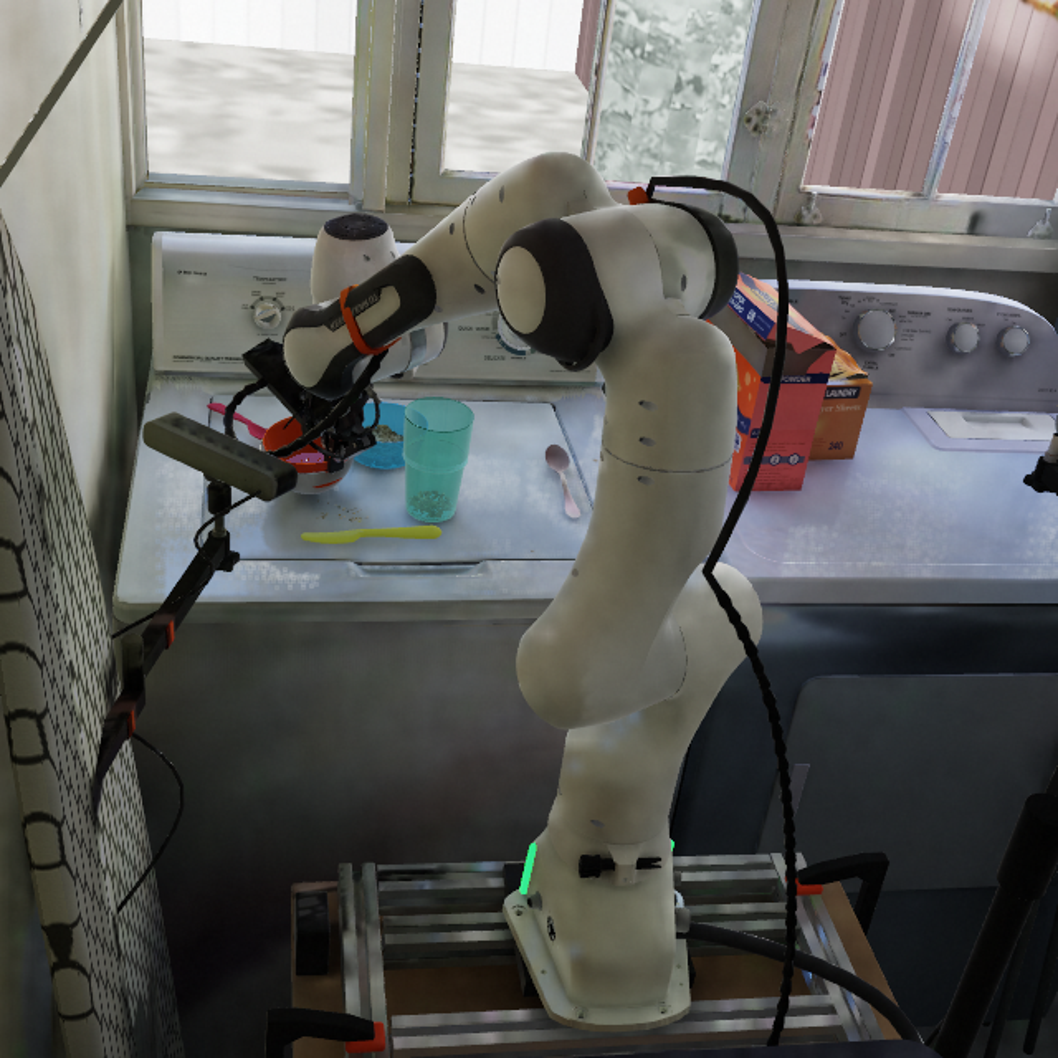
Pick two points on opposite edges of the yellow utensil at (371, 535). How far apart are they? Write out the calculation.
True span ≈ 17.2 cm
Edges: (302, 539), (441, 531)
Span in pixels = √((441 − 302)² + (539 − 531)²) = 139 px
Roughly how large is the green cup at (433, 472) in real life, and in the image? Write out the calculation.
True span ≈ 16.0 cm
Edges: (428, 522), (441, 396)
Span in pixels = √((441 − 428)² + (522 − 396)²) = 127 px
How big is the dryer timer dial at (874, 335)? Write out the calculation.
True span ≈ 6.8 cm
Edges: (874, 309), (874, 352)
Span in pixels = 352 − 309 = 43 px
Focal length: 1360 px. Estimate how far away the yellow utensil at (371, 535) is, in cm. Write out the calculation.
Distance = focal length × true span ÷ span in pixels = 1360 × 17.2 ÷ 139 = 168.3 cm
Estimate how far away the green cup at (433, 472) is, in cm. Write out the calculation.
Distance = focal length × true span ÷ span in pixels = 1360 × 16.0 ÷ 127 = 171.3 cm
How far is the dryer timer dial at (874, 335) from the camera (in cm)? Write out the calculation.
Distance = focal length × true span ÷ span in pixels = 1360 × 6.8 ÷ 43 = 215.1 cm
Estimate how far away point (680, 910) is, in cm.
132.1
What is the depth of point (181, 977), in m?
1.878
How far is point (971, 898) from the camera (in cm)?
210.4
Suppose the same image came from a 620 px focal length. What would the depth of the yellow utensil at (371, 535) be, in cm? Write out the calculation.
Distance = focal length × true span ÷ span in pixels = 620 × 17.2 ÷ 139 = 76.7 cm
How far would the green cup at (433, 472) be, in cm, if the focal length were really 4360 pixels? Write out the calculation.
Distance = focal length × true span ÷ span in pixels = 4360 × 16.0 ÷ 127 = 549.3 cm
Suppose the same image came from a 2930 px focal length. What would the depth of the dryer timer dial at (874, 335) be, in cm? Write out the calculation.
Distance = focal length × true span ÷ span in pixels = 2930 × 6.8 ÷ 43 = 463.3 cm
